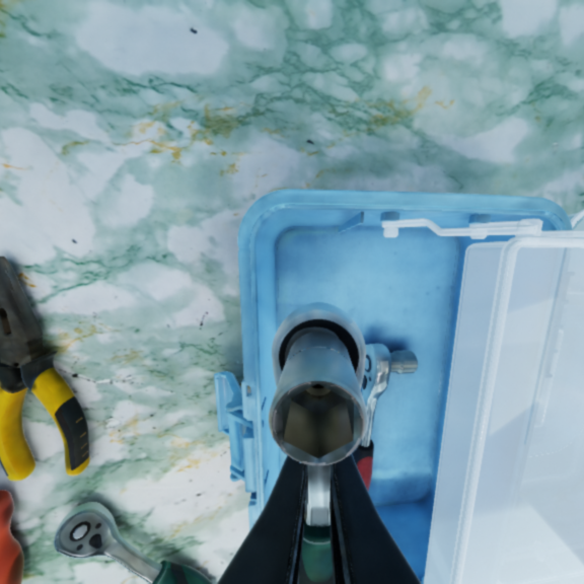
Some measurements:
[request] Distance of the green handled ratchet wrench at (94, 534) from the gripper fingertips? Roughly is fine.
[reply] 24 cm
